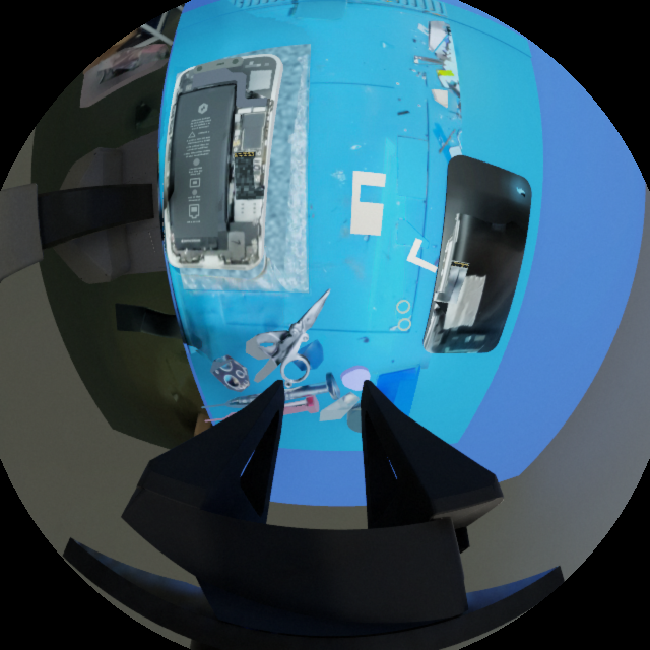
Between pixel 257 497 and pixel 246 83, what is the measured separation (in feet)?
0.689

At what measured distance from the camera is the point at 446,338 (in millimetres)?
168

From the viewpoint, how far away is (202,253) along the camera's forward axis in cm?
13.6

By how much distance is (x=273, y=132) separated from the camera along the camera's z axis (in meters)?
0.108

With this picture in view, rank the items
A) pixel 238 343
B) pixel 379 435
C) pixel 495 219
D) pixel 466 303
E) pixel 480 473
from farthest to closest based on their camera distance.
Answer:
pixel 238 343 → pixel 466 303 → pixel 495 219 → pixel 379 435 → pixel 480 473

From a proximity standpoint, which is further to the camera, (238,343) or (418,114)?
(238,343)

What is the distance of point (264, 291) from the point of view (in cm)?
15.9

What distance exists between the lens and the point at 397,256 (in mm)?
145

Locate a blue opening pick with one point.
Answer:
(314,358)

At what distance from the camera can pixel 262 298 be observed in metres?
0.161

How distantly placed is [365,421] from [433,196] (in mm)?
134

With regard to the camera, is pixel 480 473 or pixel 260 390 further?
pixel 260 390

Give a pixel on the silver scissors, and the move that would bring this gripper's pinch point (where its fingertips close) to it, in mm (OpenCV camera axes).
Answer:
[286, 355], offset (-27, -9, 62)

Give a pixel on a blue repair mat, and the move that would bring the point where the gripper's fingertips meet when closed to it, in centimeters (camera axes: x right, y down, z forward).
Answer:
(376, 80), offset (3.2, -17.9, -2.3)

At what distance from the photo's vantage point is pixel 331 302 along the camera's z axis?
0.161 m

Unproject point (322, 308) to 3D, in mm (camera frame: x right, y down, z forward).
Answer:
(-2, -11, 163)

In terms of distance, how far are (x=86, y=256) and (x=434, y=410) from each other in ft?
3.132

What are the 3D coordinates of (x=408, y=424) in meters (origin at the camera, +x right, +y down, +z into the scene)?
(0.025, 0.030, 0.066)

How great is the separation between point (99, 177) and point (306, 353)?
891 mm

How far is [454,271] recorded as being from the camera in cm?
14.3

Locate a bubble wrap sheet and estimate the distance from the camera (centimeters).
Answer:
(290, 250), 14.3 centimeters

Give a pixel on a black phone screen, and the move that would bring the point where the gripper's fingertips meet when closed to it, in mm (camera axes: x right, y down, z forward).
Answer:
(484, 287), offset (117, -58, 35)
